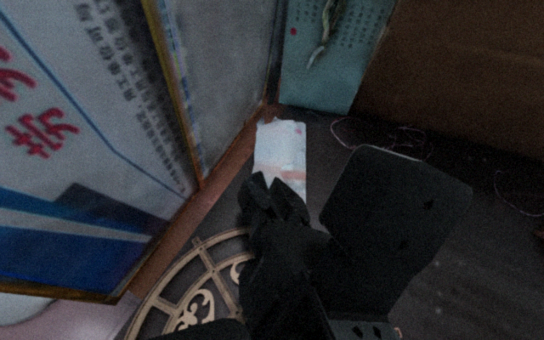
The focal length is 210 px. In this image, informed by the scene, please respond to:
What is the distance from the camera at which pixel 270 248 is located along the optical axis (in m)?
0.14

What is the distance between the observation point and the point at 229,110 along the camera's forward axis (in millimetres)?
321

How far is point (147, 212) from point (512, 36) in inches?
18.21

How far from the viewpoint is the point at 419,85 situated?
0.34 m

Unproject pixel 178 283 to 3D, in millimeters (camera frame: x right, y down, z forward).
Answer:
(-105, 127, 240)

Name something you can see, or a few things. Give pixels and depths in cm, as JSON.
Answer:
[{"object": "bronze lattice disc", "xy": [184, 303], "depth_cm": 22.4}, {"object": "framed panel", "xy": [205, 37], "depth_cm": 19.5}]

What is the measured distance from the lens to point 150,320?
21.8 cm

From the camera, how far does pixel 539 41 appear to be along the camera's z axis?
0.793ft

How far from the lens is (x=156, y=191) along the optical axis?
9.63 inches

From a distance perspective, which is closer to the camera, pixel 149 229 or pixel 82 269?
pixel 82 269

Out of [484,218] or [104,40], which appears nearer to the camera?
[104,40]

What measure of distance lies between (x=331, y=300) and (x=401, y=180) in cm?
5.9

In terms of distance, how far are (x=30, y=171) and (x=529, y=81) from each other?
1.685ft

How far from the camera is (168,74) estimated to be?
17.1 centimetres

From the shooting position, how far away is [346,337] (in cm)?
8.6

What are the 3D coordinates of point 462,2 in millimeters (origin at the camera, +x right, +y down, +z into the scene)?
(210, -185, 235)

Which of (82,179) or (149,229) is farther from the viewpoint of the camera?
(149,229)

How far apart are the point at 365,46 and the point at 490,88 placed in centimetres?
18.4
